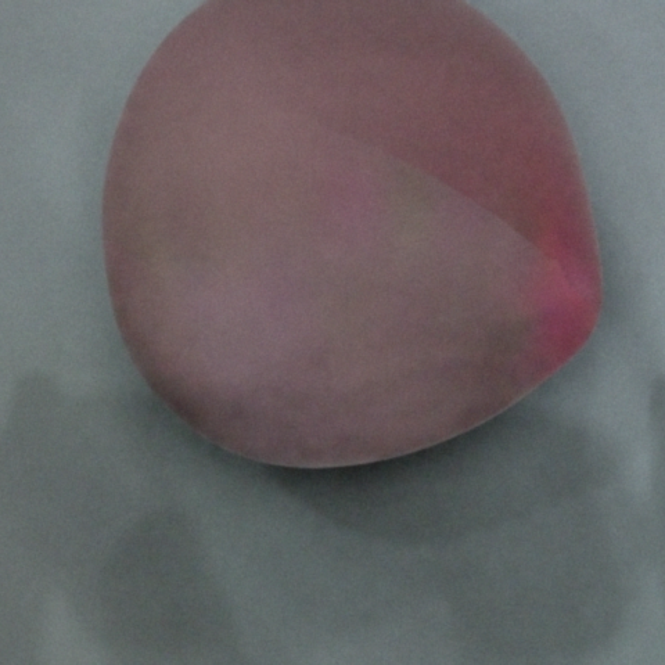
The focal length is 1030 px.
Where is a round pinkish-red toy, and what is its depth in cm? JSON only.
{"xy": [265, 153], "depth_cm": 10.7}
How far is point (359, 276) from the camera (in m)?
0.110
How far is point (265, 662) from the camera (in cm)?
14.9
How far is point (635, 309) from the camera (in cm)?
15.9
